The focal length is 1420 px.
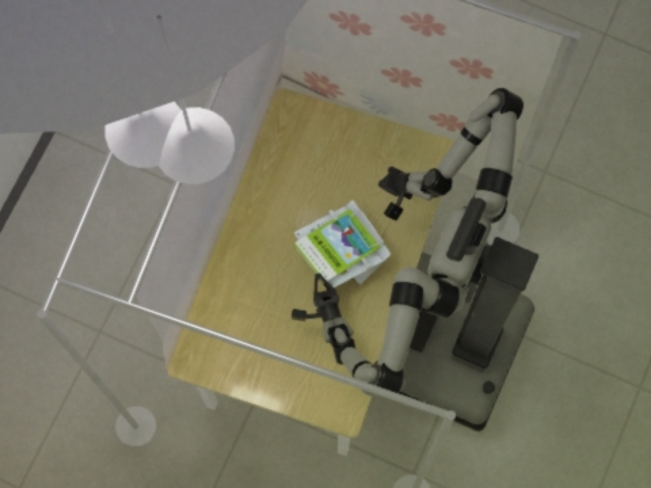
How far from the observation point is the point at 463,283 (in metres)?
3.801

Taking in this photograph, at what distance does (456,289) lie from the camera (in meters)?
3.769

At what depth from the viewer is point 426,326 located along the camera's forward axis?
4.768 metres

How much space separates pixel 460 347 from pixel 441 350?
110 mm

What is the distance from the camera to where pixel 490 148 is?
3.757m

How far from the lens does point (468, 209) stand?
3.675 meters

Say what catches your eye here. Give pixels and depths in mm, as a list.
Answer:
- white folding book stand (369, 263): 4155 mm
- green book (334, 244): 4135 mm

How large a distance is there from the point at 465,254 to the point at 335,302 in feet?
1.529

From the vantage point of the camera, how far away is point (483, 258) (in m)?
3.891

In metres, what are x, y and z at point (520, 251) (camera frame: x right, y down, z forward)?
(0.520, 0.020, 3.777)

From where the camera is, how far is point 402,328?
3.681m

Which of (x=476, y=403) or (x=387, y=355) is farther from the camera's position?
(x=476, y=403)

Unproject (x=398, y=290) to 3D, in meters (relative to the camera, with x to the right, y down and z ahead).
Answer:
(0.190, 0.123, 3.708)

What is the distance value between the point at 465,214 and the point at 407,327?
0.330m

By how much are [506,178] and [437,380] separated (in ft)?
3.883

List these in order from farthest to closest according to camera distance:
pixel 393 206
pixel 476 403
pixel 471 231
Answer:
pixel 476 403 > pixel 393 206 > pixel 471 231

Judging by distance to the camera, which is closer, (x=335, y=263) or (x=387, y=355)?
(x=387, y=355)

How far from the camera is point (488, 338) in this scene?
4384mm
